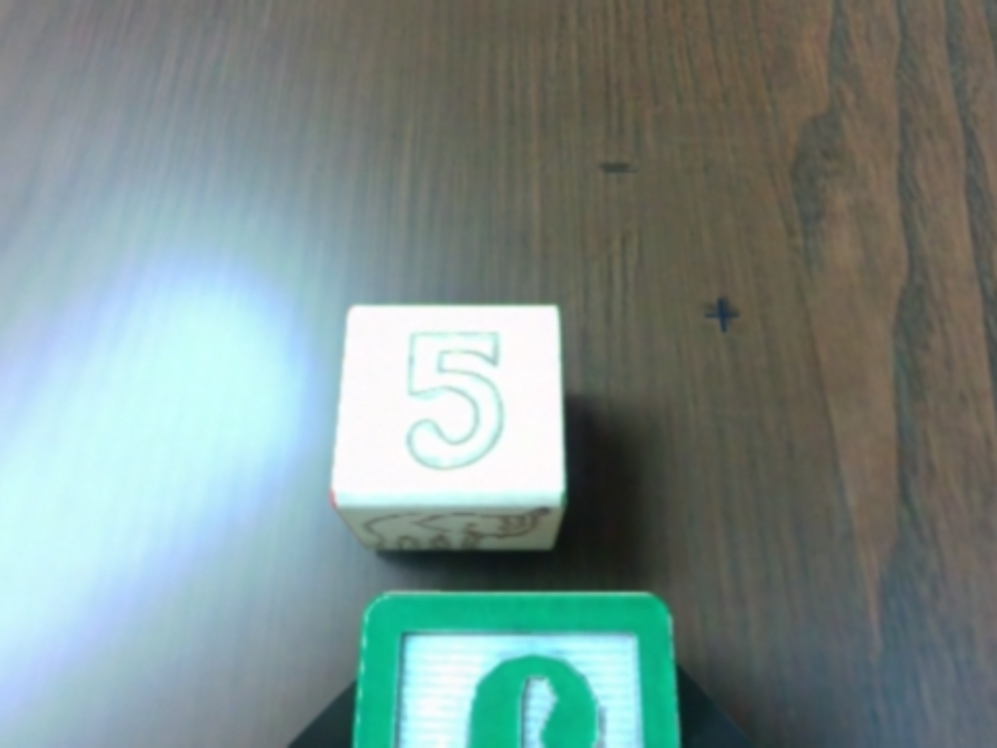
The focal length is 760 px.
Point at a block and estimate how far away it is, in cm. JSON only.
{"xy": [439, 389], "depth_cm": 10.2}
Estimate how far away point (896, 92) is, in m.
0.165
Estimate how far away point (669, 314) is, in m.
0.142
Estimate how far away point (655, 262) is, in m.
0.147
